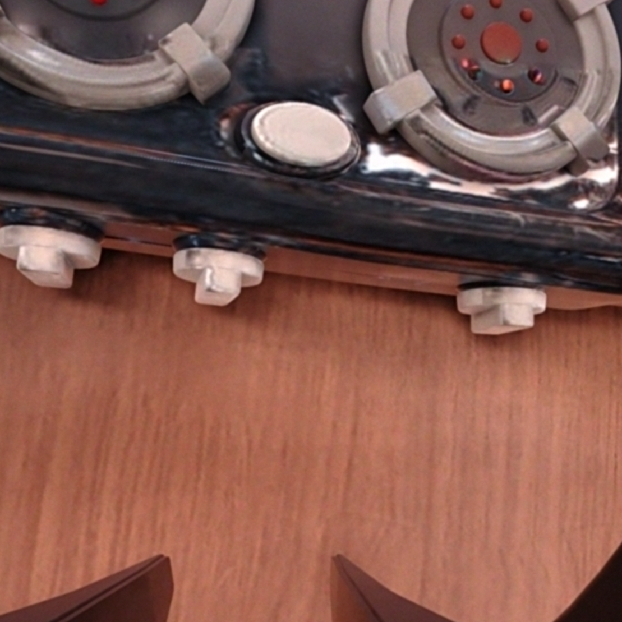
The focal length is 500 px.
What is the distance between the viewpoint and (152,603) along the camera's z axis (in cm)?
10.0

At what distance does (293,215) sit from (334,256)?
1.7cm

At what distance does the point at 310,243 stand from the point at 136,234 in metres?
0.05

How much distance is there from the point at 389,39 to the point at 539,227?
2.68 inches

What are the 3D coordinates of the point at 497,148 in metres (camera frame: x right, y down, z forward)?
(0.053, -0.046, 0.146)

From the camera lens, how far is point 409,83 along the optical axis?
140 mm

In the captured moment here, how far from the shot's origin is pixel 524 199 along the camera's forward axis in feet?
0.49

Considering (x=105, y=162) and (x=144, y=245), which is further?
(x=144, y=245)

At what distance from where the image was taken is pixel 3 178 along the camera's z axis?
123 millimetres

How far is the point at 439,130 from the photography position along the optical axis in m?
0.14

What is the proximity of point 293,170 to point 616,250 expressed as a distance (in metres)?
0.10

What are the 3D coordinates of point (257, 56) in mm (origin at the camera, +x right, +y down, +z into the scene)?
(-15, -71, 140)

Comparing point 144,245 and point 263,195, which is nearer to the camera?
point 263,195

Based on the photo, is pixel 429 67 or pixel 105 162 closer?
pixel 105 162

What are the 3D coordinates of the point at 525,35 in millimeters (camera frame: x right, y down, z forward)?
(63, -81, 152)

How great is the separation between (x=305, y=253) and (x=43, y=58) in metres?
0.08

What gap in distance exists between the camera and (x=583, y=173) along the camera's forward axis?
0.498ft

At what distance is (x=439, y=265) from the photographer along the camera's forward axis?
14.7 centimetres

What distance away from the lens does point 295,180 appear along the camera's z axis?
0.440 feet

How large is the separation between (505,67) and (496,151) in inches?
1.03

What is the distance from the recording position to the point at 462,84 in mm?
146
